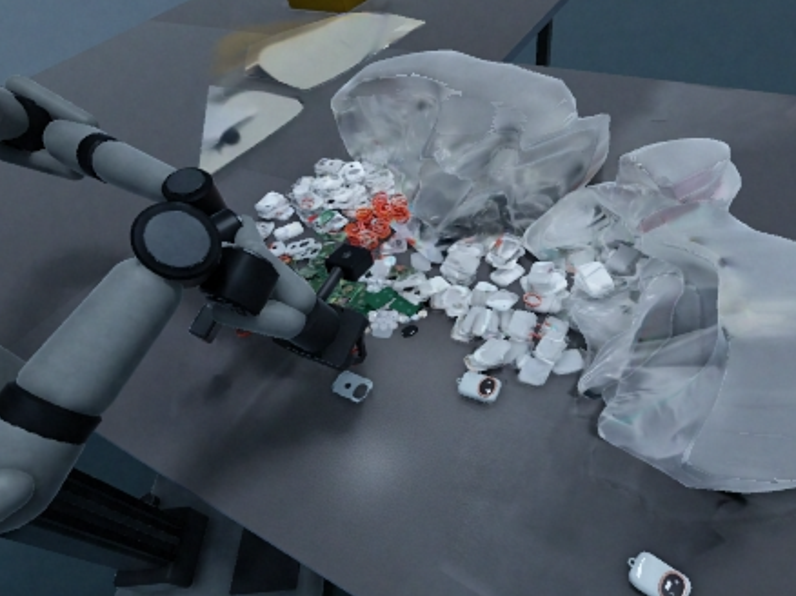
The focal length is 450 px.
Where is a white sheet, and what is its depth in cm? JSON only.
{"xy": [297, 66], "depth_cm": 129.7}
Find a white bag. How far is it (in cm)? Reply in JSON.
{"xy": [787, 346], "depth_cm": 41.2}
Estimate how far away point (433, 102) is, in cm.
81.9
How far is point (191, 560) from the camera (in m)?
1.005
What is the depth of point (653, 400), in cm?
47.1
